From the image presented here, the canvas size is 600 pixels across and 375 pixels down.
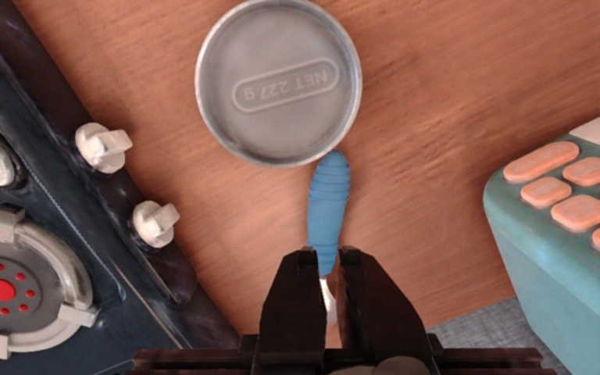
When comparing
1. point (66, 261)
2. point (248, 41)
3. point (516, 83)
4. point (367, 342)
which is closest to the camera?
point (367, 342)

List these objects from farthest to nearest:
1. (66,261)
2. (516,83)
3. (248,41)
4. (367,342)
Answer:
(516,83)
(66,261)
(248,41)
(367,342)

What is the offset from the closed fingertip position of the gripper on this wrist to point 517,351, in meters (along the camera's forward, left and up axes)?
(-0.039, -0.044, -0.008)

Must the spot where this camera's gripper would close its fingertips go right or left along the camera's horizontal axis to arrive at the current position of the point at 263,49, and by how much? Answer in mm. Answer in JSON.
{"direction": "left", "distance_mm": 24}

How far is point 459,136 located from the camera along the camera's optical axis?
204mm

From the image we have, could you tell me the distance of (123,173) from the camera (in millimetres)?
197

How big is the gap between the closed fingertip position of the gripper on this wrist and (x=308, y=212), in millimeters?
86

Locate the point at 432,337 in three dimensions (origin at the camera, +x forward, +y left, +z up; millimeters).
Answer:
(88, -33, -38)

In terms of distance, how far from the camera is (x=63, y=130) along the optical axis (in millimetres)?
166

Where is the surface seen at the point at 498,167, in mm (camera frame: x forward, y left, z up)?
(212, -119, 12)

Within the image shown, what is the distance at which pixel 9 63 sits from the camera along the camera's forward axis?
0.495 feet

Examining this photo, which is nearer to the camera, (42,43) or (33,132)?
(33,132)

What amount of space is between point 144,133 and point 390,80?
140mm

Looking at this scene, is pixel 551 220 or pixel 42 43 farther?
pixel 42 43

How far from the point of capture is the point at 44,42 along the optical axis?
18.1 cm

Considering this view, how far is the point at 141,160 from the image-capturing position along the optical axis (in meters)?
0.204

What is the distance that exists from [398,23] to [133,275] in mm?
189

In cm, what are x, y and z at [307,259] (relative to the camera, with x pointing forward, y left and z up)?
(11.2, -0.2, -2.3)

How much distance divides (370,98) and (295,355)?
0.151 meters

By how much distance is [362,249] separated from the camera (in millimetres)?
229

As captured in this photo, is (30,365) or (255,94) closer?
(255,94)

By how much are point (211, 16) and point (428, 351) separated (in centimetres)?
17.5

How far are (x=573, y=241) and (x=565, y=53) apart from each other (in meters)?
0.112

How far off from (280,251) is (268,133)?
0.100 metres

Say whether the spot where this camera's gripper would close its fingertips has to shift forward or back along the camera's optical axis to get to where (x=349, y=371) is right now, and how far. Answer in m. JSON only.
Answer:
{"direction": "back", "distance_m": 0.057}

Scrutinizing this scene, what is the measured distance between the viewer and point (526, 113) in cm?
20.1

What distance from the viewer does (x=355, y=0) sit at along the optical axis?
17.8cm
